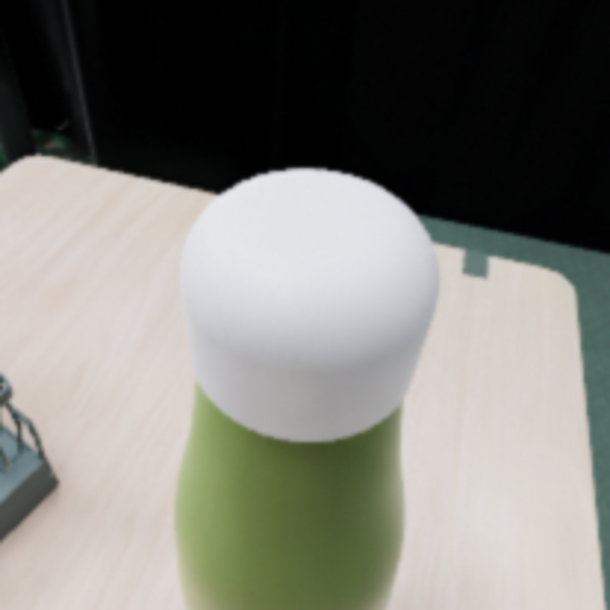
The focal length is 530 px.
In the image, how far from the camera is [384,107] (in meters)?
1.519

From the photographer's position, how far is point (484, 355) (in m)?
0.432

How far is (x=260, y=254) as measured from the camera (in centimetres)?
7.5

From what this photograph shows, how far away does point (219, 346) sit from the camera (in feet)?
0.257

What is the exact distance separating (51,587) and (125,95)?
1.495 metres

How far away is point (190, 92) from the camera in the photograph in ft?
4.706

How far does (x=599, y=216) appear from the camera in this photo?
5.207 ft

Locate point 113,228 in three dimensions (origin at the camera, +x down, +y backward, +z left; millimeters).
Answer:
(-80, -501, 201)

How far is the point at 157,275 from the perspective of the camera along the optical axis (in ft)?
1.511

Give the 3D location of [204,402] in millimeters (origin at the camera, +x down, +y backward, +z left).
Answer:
(18, -100, 21)

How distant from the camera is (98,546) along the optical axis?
0.302 meters

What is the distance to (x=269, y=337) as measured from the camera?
0.073m

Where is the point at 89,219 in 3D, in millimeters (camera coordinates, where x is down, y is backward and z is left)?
(-91, -508, 229)
